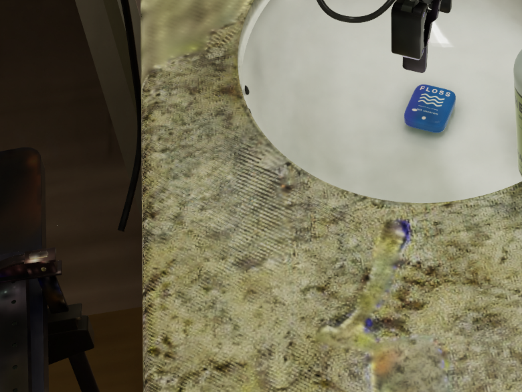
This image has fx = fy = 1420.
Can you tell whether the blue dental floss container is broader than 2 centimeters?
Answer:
Yep.
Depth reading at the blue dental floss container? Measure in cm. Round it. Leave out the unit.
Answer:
145
